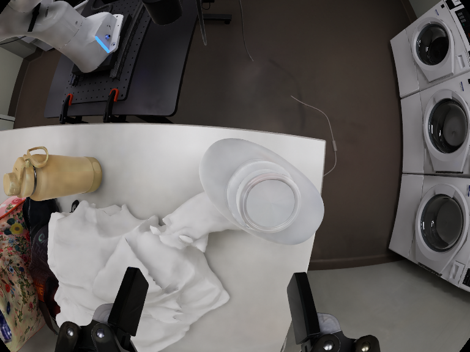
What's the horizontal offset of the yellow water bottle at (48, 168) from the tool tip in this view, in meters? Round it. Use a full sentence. Seen from the wrist camera, the yellow water bottle at (48, 168) is offset from the fingertips by 0.33 m left.
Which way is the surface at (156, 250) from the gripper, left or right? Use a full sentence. Compared with the jaws, the surface at (156, 250) is off to the left.
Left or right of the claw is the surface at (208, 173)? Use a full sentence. With respect to the fingers, the surface at (208, 173) is located on the left.
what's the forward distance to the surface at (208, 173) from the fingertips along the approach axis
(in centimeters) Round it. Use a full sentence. Along the tool axis, the surface at (208, 173) sits beyond the tool tip by 11 cm.
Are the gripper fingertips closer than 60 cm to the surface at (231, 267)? Yes
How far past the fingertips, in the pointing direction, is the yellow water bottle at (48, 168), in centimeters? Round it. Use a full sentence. Along the tool axis, the yellow water bottle at (48, 168) sits beyond the tool tip by 15 cm.
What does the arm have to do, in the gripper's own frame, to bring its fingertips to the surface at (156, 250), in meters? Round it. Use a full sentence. In the gripper frame, the offset from the fingertips to the surface at (156, 250) is 0.12 m left, 0.17 m down and 0.13 m forward.
